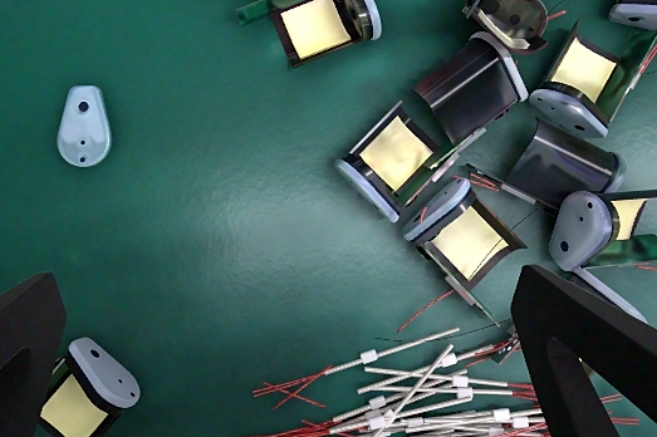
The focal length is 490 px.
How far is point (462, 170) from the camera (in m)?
0.223
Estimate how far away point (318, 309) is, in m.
0.218
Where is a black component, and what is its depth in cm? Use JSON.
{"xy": [460, 106], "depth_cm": 20.7}
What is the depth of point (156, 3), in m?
0.226
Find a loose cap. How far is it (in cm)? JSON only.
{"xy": [89, 122], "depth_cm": 21.7}
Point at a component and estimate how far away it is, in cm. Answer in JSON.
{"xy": [320, 24], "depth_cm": 22.3}
